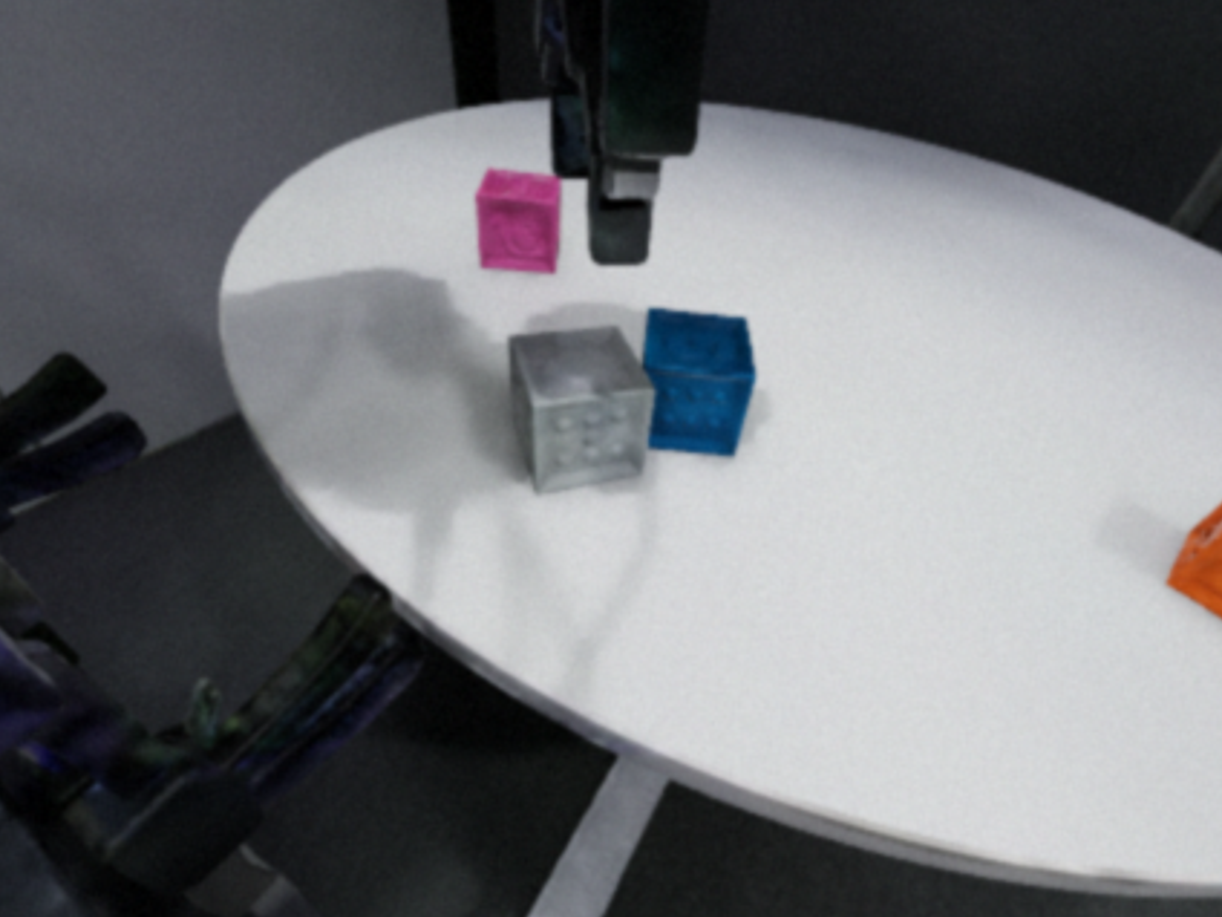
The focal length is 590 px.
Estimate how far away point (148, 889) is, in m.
0.191
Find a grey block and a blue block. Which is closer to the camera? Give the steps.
Grey block: at (609, 393), depth ≈ 25.2 cm
Blue block: at (707, 387), depth ≈ 28.8 cm
Comparison: 25.2 < 28.8
Closer to the camera: grey block
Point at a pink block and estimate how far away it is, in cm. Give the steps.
Pixel: (505, 214)
Opposite edges: (513, 270), (521, 173)
Size in pixels = sqrt((521 - 513)^2 + (270 - 173)^2) = 97 px
Physical size ≈ 7.2 cm
Depth = focal length * physical size / size in pixels = 590 * 7.2 / 97 = 43.8 cm
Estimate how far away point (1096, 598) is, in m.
0.275
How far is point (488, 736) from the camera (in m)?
0.880
